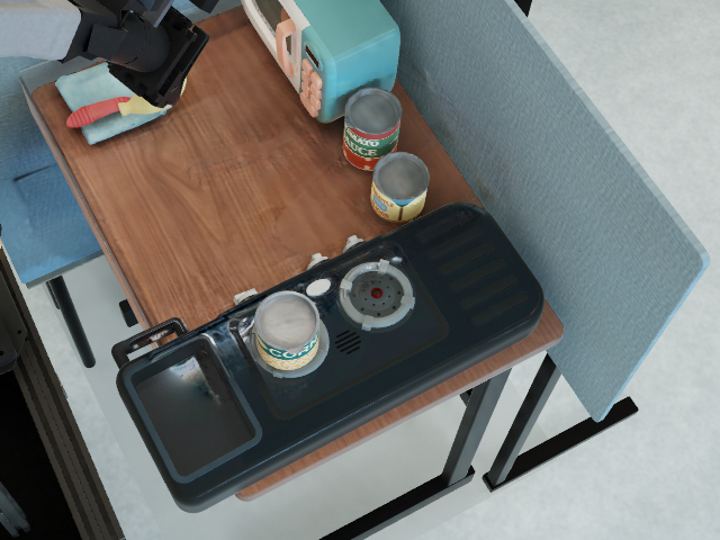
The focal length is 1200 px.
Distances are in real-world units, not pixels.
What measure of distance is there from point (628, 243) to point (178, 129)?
58.0cm

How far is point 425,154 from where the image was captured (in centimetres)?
145.5

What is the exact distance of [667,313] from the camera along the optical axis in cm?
115.5

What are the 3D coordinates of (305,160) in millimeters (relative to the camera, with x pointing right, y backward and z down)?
(-66, -1444, -132)

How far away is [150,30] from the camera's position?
4.191ft

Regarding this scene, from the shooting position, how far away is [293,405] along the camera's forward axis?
1260 mm

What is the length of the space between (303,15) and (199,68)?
19.8 centimetres

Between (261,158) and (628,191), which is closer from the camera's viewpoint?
(628,191)

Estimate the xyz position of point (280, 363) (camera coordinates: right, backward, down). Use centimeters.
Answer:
(-8.3, -125.2, 9.8)

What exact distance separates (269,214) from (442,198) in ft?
0.679

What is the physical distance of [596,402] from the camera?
1.405 metres

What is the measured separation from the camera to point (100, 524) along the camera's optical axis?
123.9 centimetres

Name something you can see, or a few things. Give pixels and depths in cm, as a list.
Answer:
- red handled fork [73,120]: 143.0 cm
- black toy stove [458,263]: 134.0 cm
- yellow pineapple can [384,207]: 138.9 cm

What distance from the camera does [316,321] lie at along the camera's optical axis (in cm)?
123.4

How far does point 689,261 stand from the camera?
1076 millimetres

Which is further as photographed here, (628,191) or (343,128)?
(343,128)

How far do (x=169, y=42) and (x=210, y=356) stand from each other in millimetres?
348

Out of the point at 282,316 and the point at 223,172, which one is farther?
the point at 223,172
